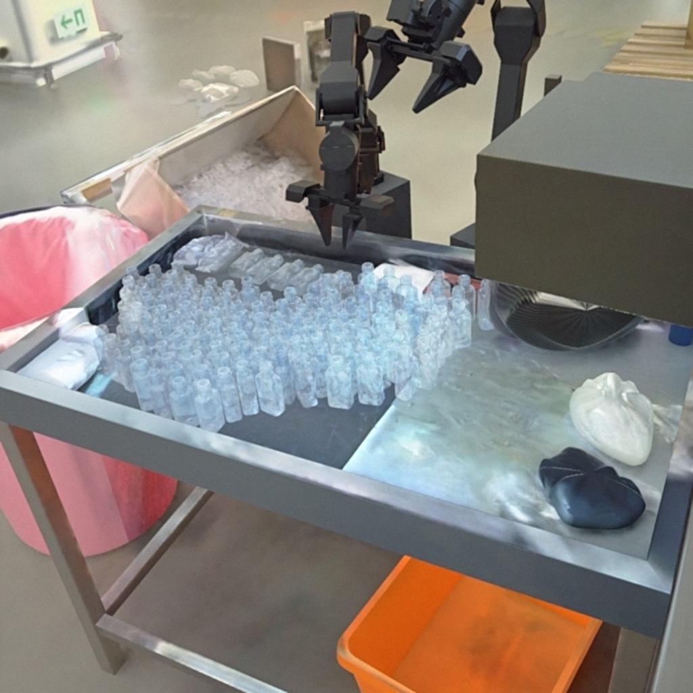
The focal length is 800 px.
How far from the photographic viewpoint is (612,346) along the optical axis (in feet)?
3.976

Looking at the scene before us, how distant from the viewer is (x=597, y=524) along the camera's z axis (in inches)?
35.96

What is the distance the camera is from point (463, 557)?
0.917m

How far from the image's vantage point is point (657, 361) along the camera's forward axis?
1176mm

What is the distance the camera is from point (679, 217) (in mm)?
725

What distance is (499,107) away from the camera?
1.401m

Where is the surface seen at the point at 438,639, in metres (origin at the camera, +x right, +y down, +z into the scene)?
(0.188, 0.597, 1.631)

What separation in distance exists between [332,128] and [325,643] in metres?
1.043

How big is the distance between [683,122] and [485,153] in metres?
0.213

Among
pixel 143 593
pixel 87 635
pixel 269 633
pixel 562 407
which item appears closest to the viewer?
pixel 562 407

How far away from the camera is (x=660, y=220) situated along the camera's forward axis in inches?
28.97

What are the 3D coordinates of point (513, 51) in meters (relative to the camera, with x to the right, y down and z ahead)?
(0.283, -0.500, 1.357)

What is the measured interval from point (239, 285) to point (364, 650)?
2.301ft

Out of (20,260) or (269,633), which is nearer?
(269,633)

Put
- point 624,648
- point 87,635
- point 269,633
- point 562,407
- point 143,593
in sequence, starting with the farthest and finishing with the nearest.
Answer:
point 143,593 > point 269,633 > point 87,635 > point 562,407 > point 624,648

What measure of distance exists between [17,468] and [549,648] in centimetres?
106.5

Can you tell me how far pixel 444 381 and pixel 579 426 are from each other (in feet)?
0.717

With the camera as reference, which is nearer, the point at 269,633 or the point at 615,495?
the point at 615,495

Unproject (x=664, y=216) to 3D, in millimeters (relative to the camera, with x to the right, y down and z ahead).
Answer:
(291, -119, 732)

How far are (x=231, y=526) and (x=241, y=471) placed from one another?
96.6cm

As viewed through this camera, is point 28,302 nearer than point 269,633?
No

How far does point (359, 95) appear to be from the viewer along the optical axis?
1.268 metres

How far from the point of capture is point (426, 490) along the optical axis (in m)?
1.001
